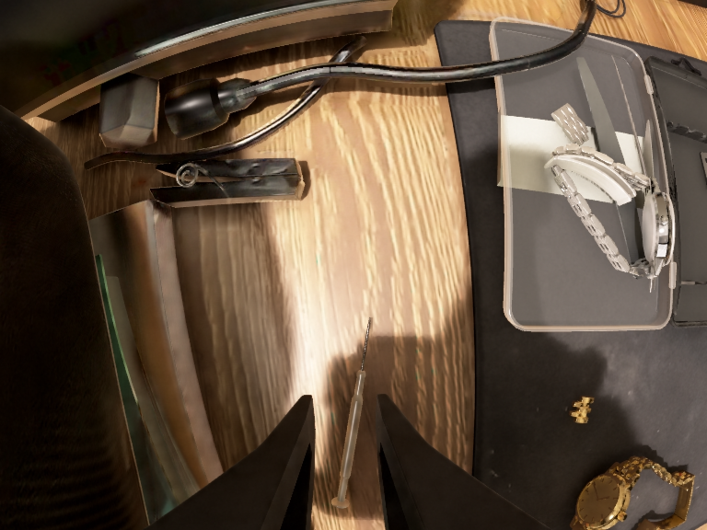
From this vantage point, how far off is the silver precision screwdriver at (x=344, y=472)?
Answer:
11.9 centimetres
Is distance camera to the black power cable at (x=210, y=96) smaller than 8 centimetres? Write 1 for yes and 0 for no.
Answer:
0
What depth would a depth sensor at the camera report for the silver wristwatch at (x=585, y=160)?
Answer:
10.8 centimetres
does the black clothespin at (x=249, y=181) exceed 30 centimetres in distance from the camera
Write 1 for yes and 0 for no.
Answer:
0
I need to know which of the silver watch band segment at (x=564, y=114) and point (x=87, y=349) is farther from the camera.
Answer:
The silver watch band segment at (x=564, y=114)
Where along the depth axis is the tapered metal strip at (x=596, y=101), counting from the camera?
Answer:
11.1 centimetres
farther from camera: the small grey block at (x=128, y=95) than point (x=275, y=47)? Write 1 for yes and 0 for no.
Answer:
0
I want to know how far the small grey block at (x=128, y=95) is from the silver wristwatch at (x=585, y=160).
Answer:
17.3 centimetres
